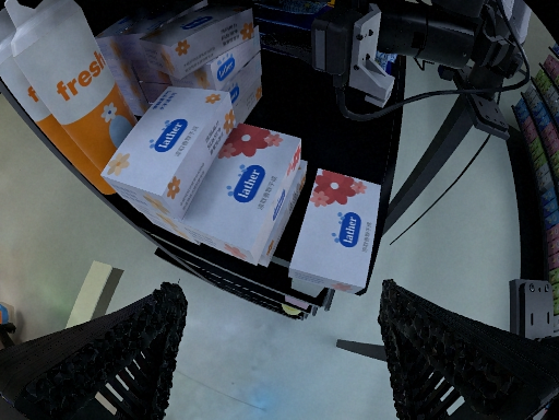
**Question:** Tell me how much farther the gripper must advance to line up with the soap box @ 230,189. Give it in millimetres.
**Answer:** 90 mm.

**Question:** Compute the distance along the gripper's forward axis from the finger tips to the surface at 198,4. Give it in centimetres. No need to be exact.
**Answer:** I'd say 21 cm.

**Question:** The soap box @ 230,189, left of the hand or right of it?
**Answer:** Left, I think.

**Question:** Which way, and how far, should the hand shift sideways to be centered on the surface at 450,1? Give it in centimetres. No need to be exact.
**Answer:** Around 13 cm to the right.

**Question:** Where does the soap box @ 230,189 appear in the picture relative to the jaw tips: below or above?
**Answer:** In the picture, the soap box @ 230,189 is above the jaw tips.

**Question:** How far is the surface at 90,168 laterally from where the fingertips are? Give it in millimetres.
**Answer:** About 203 mm to the left.

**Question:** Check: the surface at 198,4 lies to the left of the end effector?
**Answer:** yes

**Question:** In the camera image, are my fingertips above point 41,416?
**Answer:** Yes.

